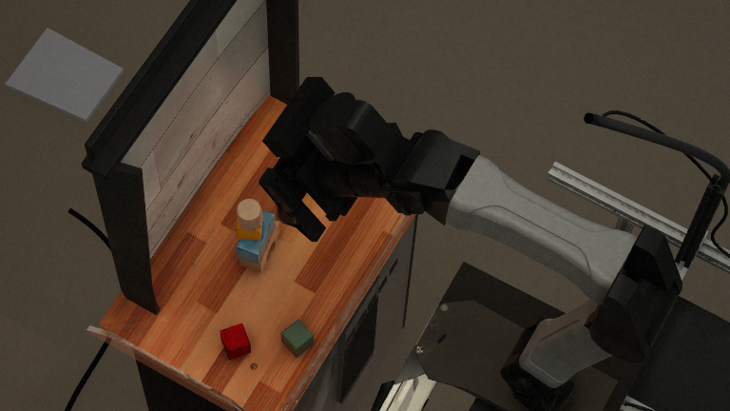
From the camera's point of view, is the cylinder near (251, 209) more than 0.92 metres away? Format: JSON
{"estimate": true}

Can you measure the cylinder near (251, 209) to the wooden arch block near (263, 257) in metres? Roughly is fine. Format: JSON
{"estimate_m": 0.1}

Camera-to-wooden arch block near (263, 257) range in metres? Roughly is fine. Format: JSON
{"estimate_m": 2.2}

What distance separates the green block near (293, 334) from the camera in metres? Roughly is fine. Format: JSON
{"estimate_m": 2.2}

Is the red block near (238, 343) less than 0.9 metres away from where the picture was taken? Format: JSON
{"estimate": false}

